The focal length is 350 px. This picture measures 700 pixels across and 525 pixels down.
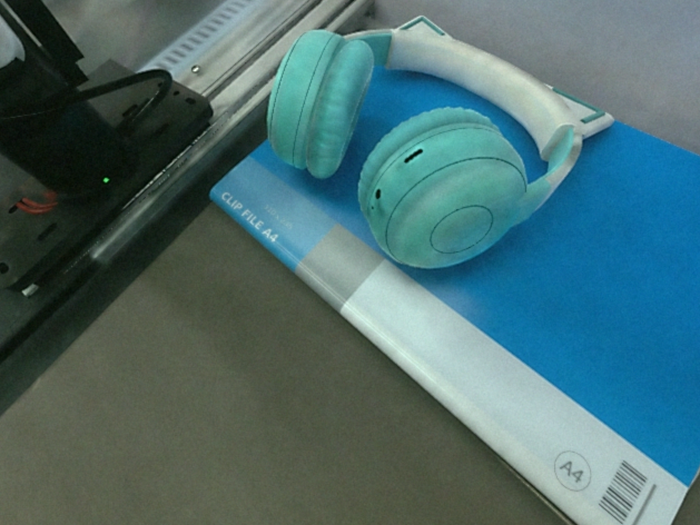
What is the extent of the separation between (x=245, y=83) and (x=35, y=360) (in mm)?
273

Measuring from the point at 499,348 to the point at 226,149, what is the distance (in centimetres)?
26.0

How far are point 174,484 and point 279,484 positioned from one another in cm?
6.0

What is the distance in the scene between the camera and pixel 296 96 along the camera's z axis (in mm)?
185

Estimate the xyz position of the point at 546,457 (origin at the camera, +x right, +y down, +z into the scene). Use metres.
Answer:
(0.096, 0.096, 0.179)

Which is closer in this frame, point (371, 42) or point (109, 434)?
point (109, 434)

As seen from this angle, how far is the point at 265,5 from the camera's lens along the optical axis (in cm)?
35.9

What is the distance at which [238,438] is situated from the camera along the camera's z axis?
203 millimetres

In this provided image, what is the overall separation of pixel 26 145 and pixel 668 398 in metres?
0.377

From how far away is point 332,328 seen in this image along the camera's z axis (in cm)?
22.5

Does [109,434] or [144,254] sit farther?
[144,254]

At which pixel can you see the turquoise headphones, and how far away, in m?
[466, 181], 0.155 m

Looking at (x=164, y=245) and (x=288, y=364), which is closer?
(x=288, y=364)

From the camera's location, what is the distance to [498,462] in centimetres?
19.3

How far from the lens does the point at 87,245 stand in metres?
0.262

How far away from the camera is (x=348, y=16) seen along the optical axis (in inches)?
13.59

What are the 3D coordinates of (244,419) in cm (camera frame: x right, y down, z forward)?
(-6.3, 9.3, 20.7)

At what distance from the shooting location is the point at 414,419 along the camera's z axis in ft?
0.664
